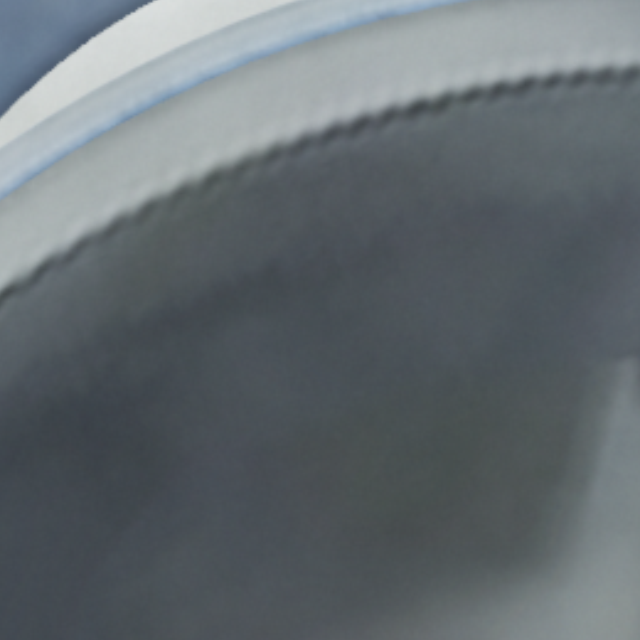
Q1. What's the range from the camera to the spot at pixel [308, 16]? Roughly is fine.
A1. Somewhere near 8 feet.

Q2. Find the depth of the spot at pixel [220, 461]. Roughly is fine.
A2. Somewhere near 7 feet.

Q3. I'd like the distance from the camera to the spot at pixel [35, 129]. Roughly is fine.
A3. Approximately 8 feet.

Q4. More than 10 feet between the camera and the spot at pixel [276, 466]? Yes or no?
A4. No.

